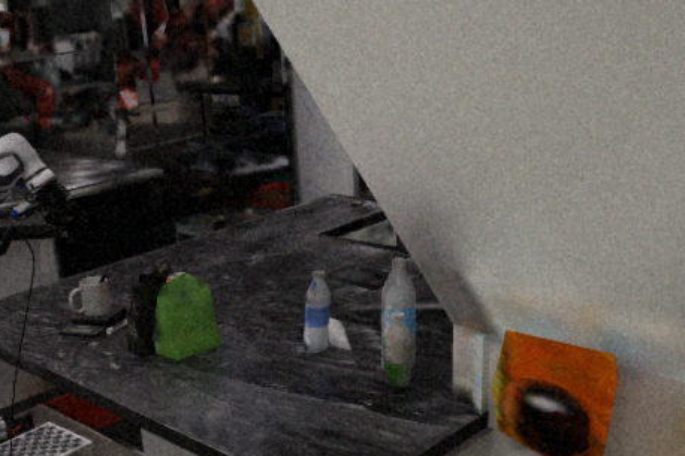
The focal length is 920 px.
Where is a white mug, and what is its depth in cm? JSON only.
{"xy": [96, 302], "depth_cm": 263.0}
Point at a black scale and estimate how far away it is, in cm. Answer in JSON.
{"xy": [93, 329], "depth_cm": 260.1}
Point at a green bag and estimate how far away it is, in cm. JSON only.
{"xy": [192, 296], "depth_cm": 236.4}
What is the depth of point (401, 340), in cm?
205.9
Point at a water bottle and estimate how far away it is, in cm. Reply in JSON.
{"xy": [317, 322], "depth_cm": 230.3}
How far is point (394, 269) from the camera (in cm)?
212.7
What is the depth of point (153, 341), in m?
2.415
